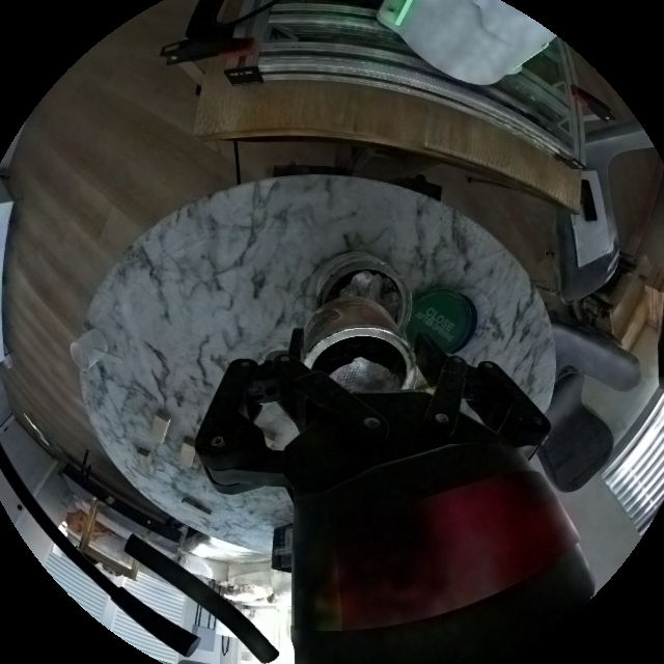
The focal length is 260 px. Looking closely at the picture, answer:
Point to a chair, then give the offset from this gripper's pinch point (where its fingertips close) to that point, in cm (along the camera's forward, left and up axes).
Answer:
[609,369], offset (28.0, -85.5, -11.6)

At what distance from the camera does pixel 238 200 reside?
0.747ft

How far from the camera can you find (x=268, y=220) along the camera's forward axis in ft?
0.79

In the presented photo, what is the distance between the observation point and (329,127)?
0.22 m

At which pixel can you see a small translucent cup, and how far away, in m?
[89, 352], 0.241 m

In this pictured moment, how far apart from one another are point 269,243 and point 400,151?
0.24m

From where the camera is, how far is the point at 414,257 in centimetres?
26.3

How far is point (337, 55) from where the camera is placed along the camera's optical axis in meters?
0.16

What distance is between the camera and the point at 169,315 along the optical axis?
27.4cm

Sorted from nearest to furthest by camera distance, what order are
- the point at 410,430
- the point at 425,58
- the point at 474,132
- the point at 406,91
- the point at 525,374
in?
the point at 410,430
the point at 425,58
the point at 406,91
the point at 474,132
the point at 525,374

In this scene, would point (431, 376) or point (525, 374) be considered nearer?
point (431, 376)

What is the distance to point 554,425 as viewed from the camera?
894mm

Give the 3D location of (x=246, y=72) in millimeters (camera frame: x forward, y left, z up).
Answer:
(158, 89, 272)

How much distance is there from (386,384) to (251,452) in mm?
147

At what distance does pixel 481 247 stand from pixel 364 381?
21.7cm

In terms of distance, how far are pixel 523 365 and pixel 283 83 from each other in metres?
0.53

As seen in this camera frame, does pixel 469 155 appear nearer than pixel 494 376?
No

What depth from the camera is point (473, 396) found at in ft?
0.41

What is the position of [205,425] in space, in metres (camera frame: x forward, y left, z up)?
(0.076, 0.043, -0.032)
